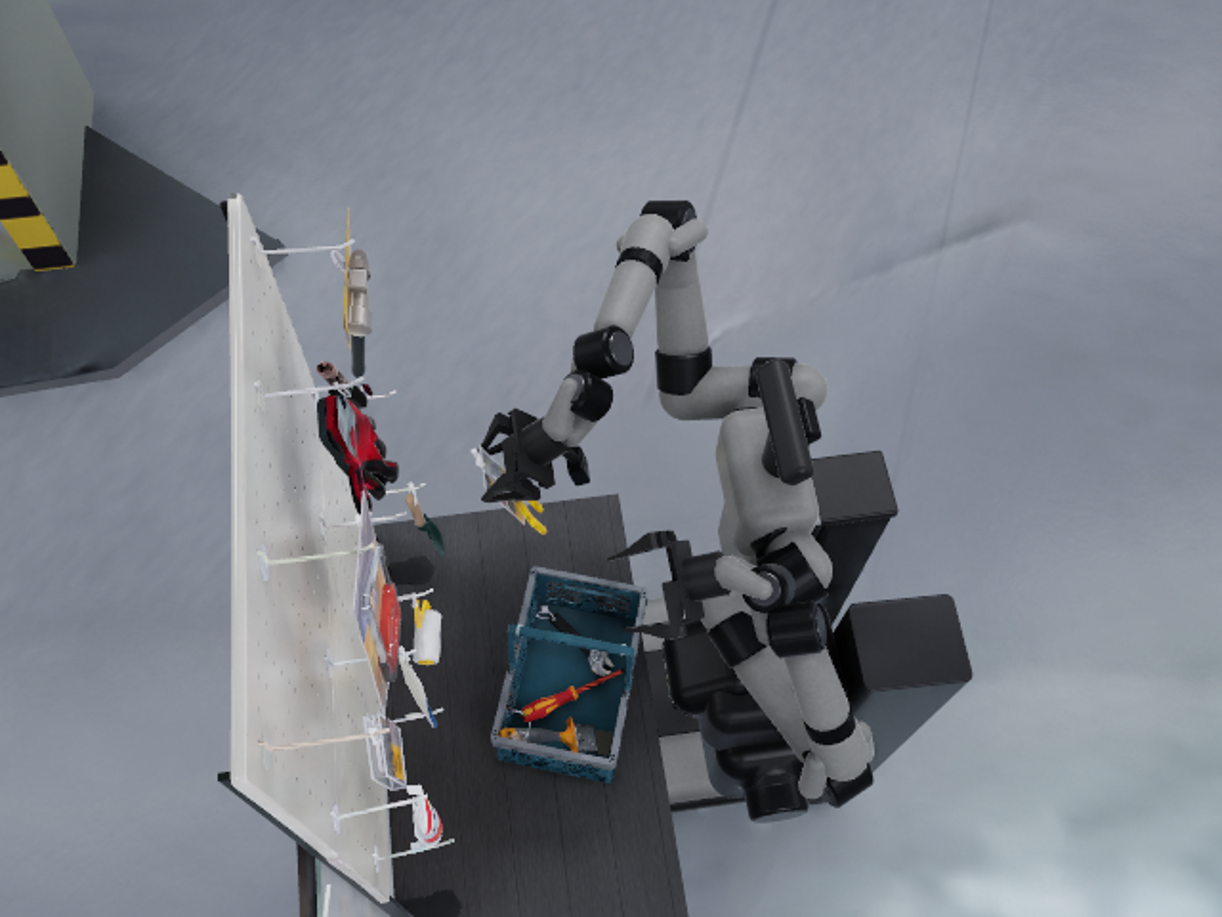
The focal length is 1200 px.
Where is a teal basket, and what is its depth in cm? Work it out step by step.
Pixel: (541, 654)
Opposite edges: (548, 769), (585, 575)
Span in pixels = sqrt((585 - 548)^2 + (769 - 575)^2) = 197 px
Actual span ≈ 33.0 cm
Depth = focal length * actual span / span in pixels = 1200 * 33.0 / 197 = 201.0 cm
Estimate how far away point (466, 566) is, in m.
2.163
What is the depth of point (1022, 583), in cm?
308.0
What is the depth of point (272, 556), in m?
1.136
